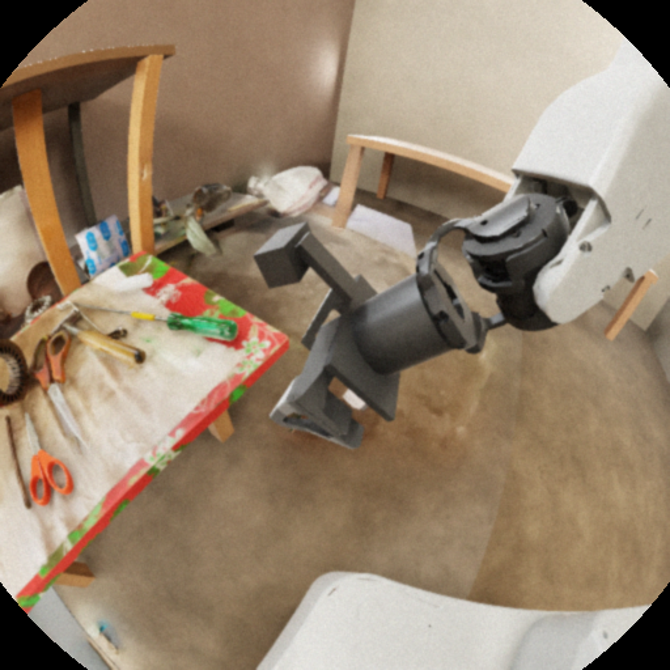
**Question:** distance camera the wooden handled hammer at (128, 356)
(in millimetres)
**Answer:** 305

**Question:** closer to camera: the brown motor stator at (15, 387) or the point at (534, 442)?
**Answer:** brown motor stator at (15, 387)

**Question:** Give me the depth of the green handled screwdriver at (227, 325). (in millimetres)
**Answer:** 356

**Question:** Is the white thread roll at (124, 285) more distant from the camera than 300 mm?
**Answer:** Yep

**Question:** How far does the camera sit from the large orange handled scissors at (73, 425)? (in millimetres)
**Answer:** 228

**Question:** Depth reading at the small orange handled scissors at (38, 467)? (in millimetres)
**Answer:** 172

